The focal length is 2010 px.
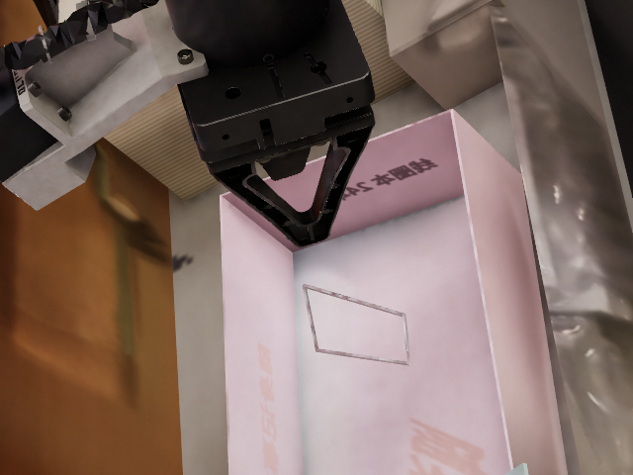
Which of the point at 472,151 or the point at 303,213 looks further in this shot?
the point at 472,151

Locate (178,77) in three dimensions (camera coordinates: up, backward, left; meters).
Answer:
(0.056, -0.701, 0.048)

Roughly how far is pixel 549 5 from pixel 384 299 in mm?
192

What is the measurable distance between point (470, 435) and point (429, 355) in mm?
63

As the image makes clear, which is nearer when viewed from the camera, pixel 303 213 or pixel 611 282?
pixel 303 213

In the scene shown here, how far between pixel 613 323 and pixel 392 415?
0.153 metres

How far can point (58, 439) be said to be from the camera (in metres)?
1.084

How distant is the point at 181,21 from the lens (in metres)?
0.700

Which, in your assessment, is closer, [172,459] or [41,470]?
[41,470]

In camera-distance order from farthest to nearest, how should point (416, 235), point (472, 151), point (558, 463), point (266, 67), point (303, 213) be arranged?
point (416, 235) > point (472, 151) > point (558, 463) > point (303, 213) > point (266, 67)

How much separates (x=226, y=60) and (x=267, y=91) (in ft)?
0.067

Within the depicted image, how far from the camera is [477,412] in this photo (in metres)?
1.060

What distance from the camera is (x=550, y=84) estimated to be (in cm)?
109.6

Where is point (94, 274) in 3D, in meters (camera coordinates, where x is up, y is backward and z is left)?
(-0.022, -1.190, 0.131)

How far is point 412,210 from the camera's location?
116.1cm

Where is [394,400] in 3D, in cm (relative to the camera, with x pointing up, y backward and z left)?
(-8.9, -110.0, -4.2)

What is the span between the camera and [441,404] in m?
1.078

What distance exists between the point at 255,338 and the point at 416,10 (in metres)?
0.210

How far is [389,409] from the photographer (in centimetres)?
109.9

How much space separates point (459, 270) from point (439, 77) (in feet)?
0.399

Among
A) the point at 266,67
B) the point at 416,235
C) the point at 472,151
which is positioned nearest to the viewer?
the point at 266,67

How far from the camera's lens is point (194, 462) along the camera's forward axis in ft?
3.851

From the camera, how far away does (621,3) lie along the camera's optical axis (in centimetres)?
134.9
